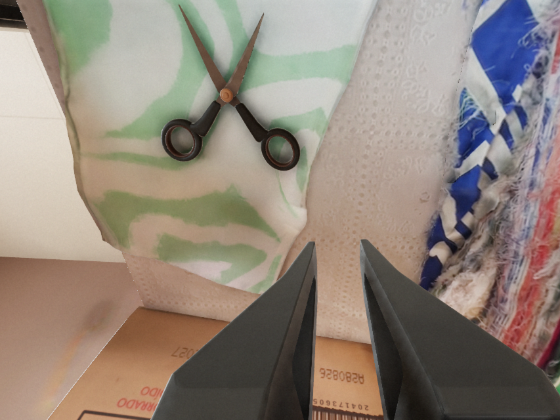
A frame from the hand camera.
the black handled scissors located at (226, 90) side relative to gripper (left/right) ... left
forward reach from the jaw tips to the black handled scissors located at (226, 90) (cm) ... 12.2
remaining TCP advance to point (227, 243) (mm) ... 126
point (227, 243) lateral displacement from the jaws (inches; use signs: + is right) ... -4.4
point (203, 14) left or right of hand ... left
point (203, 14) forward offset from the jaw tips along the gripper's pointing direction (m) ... 0.132
